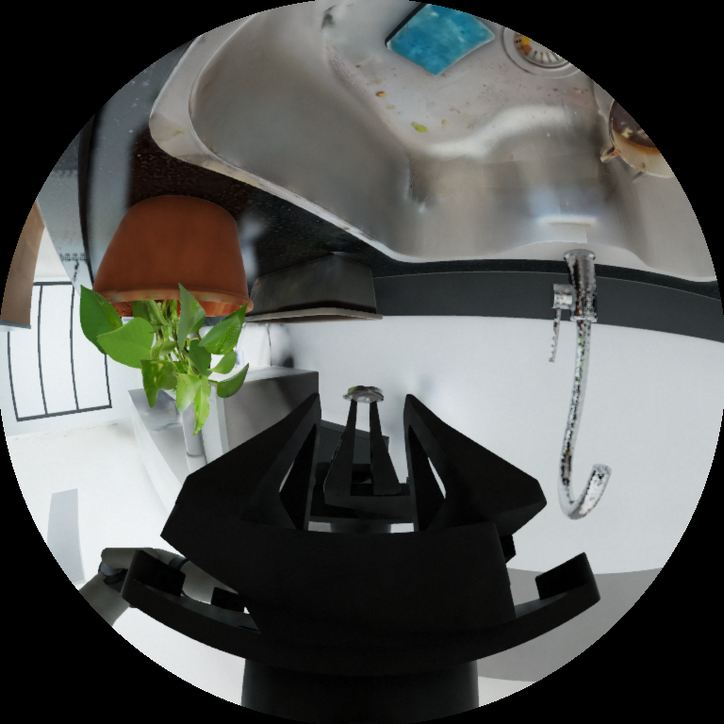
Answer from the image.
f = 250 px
Relative to the end effector, the large terracotta pot at (x=162, y=238) falls on the left.
Point (x=542, y=248) lies to the gripper's right.
The forward distance from the fingertips along the tool axis to the dark rectangular planter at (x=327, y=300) is 298 mm.
Depth-wise, along the approach, the large terracotta pot at (x=162, y=238) lies in front of the fingers by 93 mm.
The horizontal offset in the image from the tool tip to the faucet lever is 272 mm to the right.
